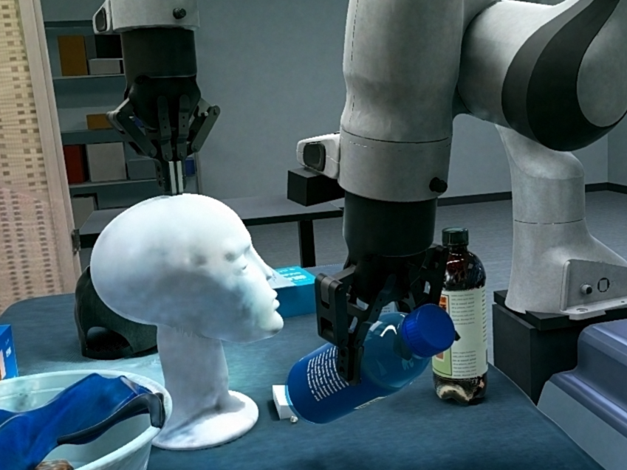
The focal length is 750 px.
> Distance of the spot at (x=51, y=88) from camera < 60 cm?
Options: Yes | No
No
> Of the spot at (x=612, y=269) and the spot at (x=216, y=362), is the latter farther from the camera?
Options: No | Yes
No
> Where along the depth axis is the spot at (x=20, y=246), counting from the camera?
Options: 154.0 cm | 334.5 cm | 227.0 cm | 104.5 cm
154.0 cm
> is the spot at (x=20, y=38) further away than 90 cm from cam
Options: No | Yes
Yes
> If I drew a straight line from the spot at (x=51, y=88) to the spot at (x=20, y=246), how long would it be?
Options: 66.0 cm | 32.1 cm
32.1 cm
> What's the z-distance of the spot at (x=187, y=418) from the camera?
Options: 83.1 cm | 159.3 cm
83.1 cm
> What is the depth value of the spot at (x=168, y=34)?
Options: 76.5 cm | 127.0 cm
76.5 cm
